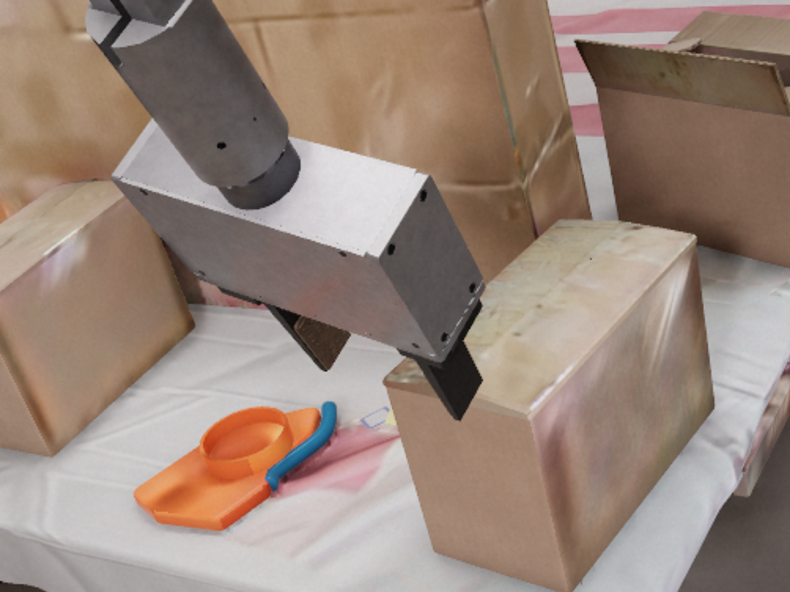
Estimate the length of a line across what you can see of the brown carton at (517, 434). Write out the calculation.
True span ≈ 26.7 cm
Edge pixels: (431, 545), (675, 231)
Apparent span = sqrt((675 - 431)^2 + (545 - 231)^2) = 398 px
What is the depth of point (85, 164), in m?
1.200
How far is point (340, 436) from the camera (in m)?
0.997
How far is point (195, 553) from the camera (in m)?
0.912
